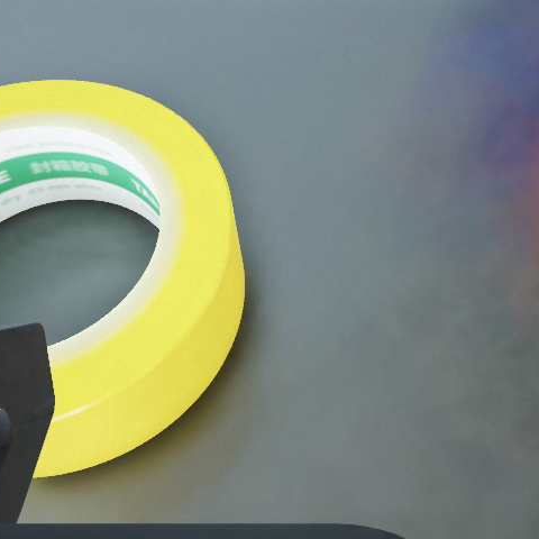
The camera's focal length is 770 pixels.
Operator: Exercise: find the lateral displacement from the fingertips to the yellow tape roll at (97,143).
Robot: Left 77 millimeters.
Operator: For the fingers to point straight at the spot at (172,5), how much horizontal and vertical travel is needed?
Robot: Left 72 millimeters, up 36 millimeters.
Operator: is the gripper right of the spot at (485,45)
Robot: No.
Operator: Need to know: does aligning with the spot at (5,5) require a leftward move of the jaws?
Robot: Yes.
Operator: How far must I push the gripper forward so the fingertips line up with the yellow tape roll at (97,143)?
Robot: 135 millimeters.
